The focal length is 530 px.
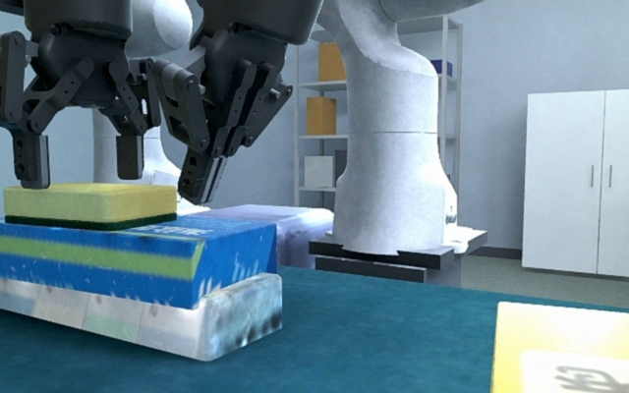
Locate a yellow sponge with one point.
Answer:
(83, 213)

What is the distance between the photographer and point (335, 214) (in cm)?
68.7

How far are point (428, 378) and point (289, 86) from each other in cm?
22.3

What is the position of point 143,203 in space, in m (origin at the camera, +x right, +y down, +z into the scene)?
(-0.122, 0.005, 0.379)

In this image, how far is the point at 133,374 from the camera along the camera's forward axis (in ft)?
0.995

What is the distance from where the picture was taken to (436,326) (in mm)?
386

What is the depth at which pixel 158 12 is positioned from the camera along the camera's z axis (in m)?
0.824

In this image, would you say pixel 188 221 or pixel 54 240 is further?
pixel 188 221

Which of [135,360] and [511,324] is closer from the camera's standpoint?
[511,324]

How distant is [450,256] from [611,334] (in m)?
0.422

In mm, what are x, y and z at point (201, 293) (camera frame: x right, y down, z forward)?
(-69, 59, 323)

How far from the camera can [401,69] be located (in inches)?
23.64

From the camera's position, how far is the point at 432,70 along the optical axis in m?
0.624

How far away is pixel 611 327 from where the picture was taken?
196mm

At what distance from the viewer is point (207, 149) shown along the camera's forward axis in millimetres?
348

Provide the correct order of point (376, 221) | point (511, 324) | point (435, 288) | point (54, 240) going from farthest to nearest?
point (376, 221) → point (435, 288) → point (54, 240) → point (511, 324)

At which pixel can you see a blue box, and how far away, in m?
(183,276), 0.318 m

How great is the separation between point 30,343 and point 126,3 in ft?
0.824

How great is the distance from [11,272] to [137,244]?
0.426 ft
